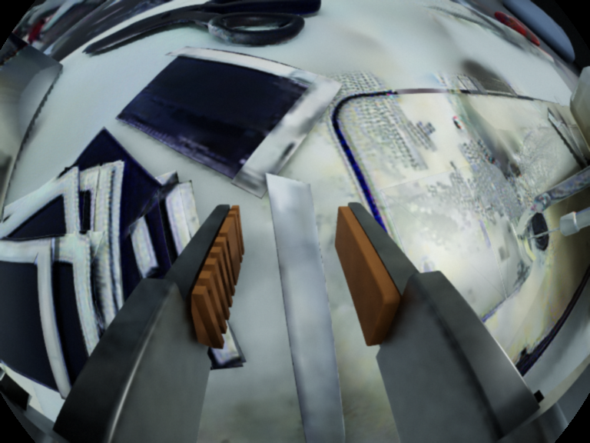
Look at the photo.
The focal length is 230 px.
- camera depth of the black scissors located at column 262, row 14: 12.0 centimeters.
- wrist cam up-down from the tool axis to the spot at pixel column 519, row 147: Up: 3.3 centimeters.
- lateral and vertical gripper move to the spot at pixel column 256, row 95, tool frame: Left: 1.5 centimeters, then up: 4.2 centimeters.
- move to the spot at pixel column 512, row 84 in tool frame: Right: 22.8 centimeters, then up: 9.7 centimeters, then forward: 11.1 centimeters.
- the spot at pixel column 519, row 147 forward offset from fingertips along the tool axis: 5.0 centimeters.
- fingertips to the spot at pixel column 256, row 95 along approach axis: 5.5 centimeters.
